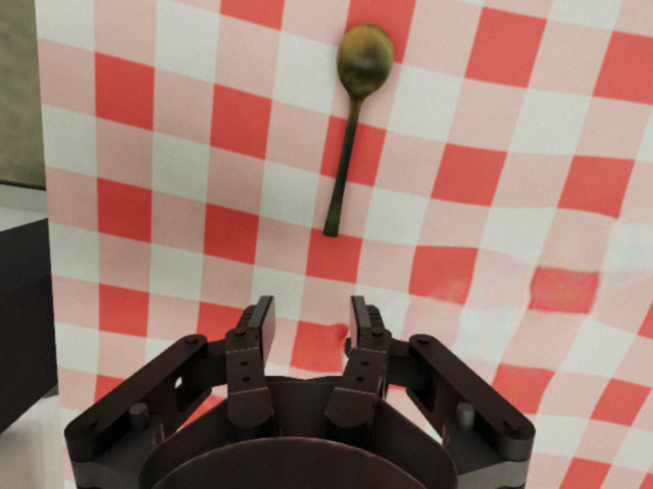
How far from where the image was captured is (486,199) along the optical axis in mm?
268

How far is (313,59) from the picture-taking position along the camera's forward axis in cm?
24.6

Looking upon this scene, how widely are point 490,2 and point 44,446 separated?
71.2cm

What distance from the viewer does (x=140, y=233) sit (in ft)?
0.923

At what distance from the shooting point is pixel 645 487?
1.096 feet

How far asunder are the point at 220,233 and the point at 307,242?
0.064 metres

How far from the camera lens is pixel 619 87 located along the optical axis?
0.246m

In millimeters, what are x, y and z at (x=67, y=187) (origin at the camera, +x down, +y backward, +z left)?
(-41, -273, 185)

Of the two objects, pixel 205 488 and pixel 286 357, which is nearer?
pixel 205 488

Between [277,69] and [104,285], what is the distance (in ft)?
0.676

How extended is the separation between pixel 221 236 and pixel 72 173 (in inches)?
4.43

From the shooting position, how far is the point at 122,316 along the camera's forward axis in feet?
0.986

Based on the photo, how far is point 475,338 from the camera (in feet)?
0.978

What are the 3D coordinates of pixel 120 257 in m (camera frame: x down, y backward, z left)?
(0.010, -0.287, 0.155)

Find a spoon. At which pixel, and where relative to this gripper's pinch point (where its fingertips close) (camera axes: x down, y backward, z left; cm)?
(374, 46), offset (-16.1, -3.7, -3.8)

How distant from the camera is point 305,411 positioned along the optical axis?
11.6 centimetres

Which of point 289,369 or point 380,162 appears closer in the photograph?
point 380,162
